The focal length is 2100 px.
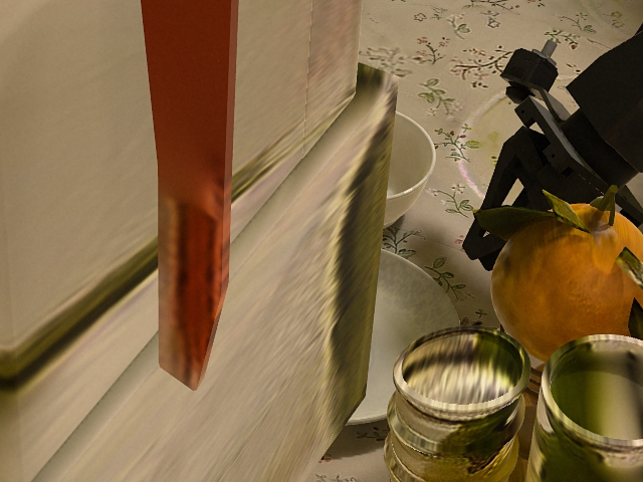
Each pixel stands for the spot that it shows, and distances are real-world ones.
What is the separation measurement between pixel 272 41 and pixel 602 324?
0.352 metres

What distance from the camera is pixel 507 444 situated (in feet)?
3.801

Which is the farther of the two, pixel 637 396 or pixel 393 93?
pixel 637 396

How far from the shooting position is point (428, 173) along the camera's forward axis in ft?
4.764

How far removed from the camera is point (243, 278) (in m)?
0.948

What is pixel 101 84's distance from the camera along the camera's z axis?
2.503 ft

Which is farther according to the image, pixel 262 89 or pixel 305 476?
pixel 305 476

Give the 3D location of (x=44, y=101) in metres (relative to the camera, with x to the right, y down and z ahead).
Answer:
(-0.096, -0.048, 0.727)

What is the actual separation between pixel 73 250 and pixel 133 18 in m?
0.092

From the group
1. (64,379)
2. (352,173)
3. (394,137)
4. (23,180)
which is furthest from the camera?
(394,137)

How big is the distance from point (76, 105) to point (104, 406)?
0.551 ft

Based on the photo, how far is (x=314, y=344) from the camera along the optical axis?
1081 mm

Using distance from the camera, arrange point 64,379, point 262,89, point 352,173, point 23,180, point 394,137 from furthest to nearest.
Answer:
point 394,137 > point 352,173 > point 262,89 > point 64,379 > point 23,180

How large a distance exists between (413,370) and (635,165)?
26.2cm

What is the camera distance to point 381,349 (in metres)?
1.381

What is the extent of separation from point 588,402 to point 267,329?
20.6 cm

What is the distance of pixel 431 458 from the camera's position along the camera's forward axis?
1146 millimetres

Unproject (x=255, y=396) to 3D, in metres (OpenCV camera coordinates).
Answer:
(-0.032, 0.076, 1.024)

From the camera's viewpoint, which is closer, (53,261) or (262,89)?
(53,261)

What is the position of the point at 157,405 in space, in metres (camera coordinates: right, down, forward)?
(-0.071, 0.071, 0.907)

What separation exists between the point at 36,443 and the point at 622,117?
1.931ft

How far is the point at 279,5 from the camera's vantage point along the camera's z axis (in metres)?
0.893

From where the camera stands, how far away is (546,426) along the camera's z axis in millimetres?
1102
